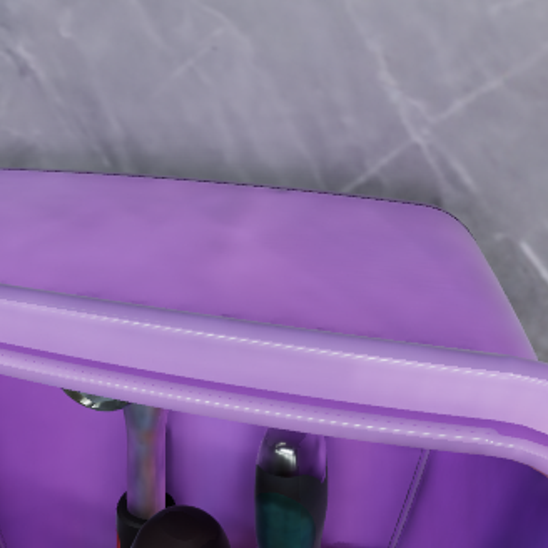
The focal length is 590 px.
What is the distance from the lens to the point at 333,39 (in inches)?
4.21

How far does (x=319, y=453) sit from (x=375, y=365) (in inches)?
3.36

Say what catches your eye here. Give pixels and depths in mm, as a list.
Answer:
- silver ratchet wrench (286, 538): 130 mm

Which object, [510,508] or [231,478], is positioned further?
[231,478]

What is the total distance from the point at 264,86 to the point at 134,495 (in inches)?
4.27

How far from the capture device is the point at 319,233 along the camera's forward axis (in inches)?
3.66

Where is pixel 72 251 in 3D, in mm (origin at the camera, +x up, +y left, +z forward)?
(3, 28, 80)

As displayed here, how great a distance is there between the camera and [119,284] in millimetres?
72

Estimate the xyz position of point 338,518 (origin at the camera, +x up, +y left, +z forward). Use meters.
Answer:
(-0.070, -0.020, 0.160)

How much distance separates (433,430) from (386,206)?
6.4cm

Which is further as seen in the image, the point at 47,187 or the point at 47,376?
the point at 47,187

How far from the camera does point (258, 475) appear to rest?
129mm

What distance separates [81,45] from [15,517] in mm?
162

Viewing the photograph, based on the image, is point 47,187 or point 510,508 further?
point 47,187

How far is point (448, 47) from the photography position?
105 millimetres

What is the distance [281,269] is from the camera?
0.259ft

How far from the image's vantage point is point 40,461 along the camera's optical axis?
6.63 inches

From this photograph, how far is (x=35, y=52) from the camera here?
114 mm
